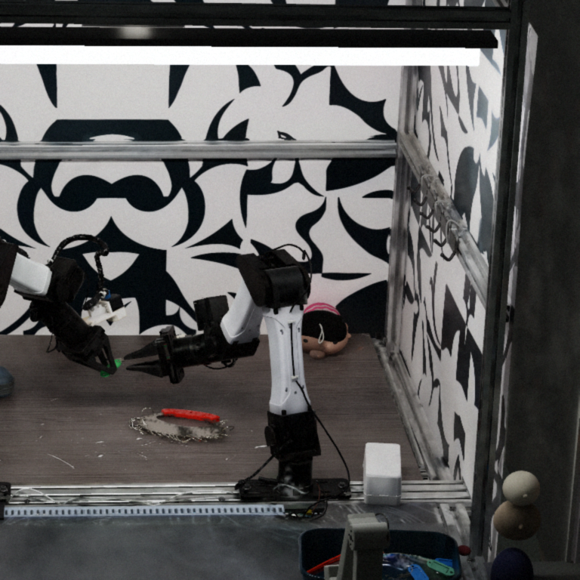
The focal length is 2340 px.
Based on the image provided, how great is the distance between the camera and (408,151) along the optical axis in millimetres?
4694

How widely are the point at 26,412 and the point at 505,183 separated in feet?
3.94

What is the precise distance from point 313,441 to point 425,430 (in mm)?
463

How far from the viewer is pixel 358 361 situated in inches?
189.81

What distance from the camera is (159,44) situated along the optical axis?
11.862 ft

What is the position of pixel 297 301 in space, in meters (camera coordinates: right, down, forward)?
(0.014, 0.021, 4.151)

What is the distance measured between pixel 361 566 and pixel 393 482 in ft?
2.57

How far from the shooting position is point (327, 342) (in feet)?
15.76

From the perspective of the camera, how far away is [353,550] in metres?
3.40

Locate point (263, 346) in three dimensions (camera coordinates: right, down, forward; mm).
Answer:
(-56, 117, 4878)

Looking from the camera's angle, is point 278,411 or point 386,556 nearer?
point 386,556

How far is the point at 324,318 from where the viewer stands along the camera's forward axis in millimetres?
4811

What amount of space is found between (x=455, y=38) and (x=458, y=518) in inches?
37.81

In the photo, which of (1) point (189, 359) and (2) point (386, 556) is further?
(1) point (189, 359)

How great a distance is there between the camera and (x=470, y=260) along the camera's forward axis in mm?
4093

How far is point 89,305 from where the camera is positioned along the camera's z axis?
14.465 feet

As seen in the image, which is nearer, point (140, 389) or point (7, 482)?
point (7, 482)

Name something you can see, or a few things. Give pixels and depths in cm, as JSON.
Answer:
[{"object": "white box", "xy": [375, 460], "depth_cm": 424.7}, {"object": "brown ball", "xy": [519, 526], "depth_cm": 390.5}]
